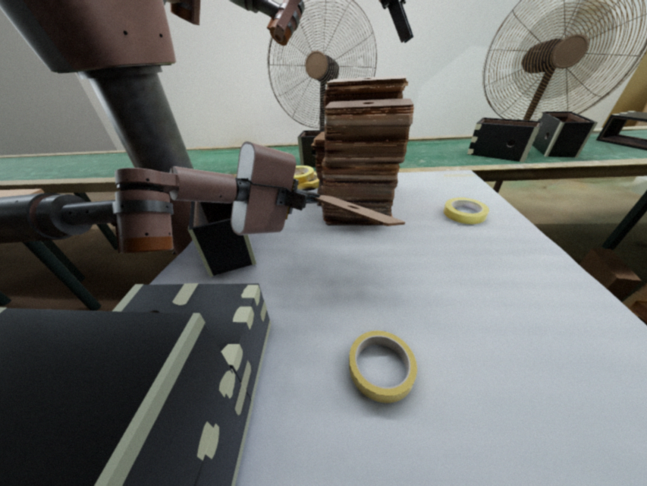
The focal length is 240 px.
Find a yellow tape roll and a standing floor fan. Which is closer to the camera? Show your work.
Yellow tape roll: pixel (366, 387), depth ≈ 33.6 cm
Standing floor fan: pixel (328, 39), depth ≈ 137.4 cm
Comparison: 33.6 < 137.4
Closer: yellow tape roll
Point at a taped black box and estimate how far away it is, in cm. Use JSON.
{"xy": [216, 471], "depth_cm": 24.3}
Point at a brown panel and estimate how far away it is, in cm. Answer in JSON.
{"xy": [366, 212], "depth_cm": 47.0}
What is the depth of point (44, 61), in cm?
53.2
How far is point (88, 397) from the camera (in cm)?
16.5
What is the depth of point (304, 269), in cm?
56.7
